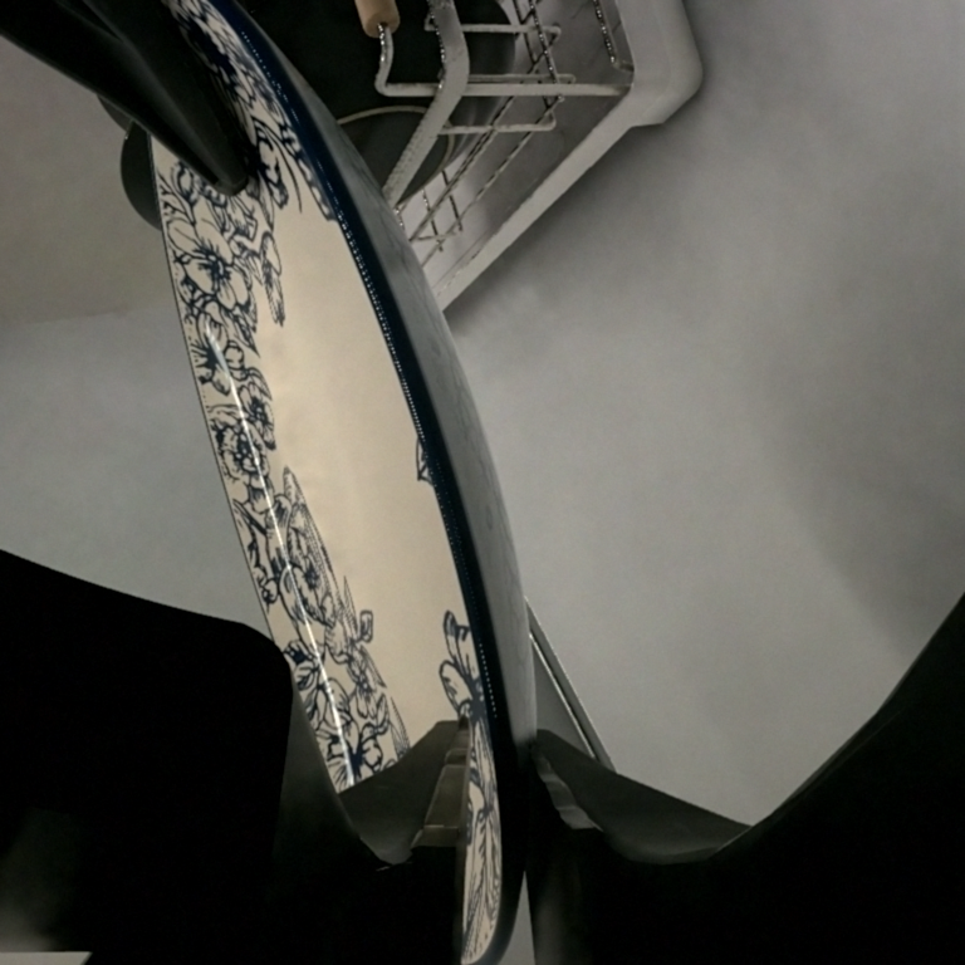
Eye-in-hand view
What's the distance from the claw tips to the wire dish rack @ 375,16? A rough figure will do.

Around 0.27 m, I'd say.

